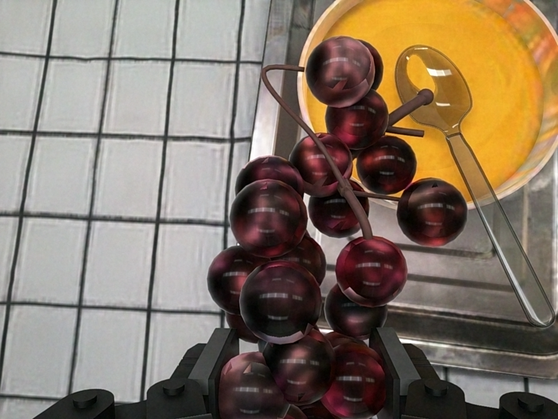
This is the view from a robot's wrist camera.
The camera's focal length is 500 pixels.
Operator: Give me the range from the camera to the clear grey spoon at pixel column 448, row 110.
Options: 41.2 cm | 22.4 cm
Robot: 22.4 cm
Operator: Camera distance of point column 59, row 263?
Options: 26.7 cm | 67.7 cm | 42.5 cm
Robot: 26.7 cm
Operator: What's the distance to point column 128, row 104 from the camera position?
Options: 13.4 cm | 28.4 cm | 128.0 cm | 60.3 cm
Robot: 28.4 cm
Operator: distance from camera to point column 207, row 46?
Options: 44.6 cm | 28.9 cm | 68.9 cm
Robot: 28.9 cm
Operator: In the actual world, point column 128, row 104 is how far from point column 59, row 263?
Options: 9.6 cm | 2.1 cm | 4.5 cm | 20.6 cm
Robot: 9.6 cm
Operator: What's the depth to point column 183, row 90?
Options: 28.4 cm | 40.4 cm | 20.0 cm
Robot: 28.4 cm
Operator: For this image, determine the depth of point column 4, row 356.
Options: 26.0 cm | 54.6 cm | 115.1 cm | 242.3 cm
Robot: 26.0 cm
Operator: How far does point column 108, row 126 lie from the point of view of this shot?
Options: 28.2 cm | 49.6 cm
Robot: 28.2 cm
